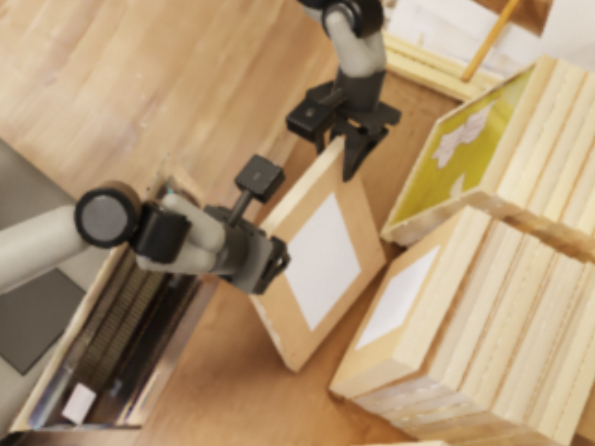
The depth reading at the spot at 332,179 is 1.42 metres.
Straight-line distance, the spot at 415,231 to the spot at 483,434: 0.31 metres.
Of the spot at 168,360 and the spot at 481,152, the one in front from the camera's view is the spot at 481,152.
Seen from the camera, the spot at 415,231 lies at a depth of 1.60 metres.
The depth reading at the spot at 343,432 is 1.58 metres.
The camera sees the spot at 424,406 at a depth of 1.43 metres.
